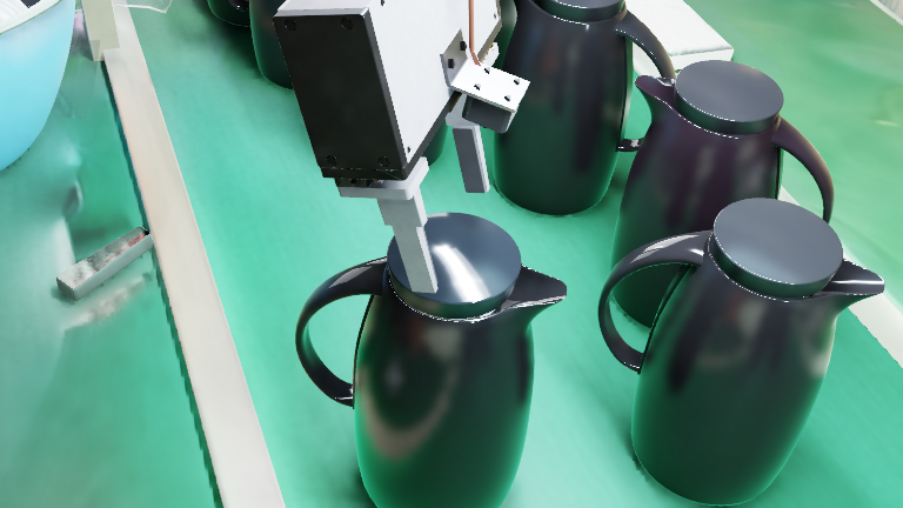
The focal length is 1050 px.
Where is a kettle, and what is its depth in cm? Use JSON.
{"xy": [423, 441], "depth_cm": 64.1}
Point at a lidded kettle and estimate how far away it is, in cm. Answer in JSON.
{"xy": [714, 445], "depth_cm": 69.2}
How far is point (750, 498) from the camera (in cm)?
74.3
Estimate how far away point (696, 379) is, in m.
0.669
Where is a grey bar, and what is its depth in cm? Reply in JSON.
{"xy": [66, 281], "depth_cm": 86.2}
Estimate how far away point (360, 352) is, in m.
0.656
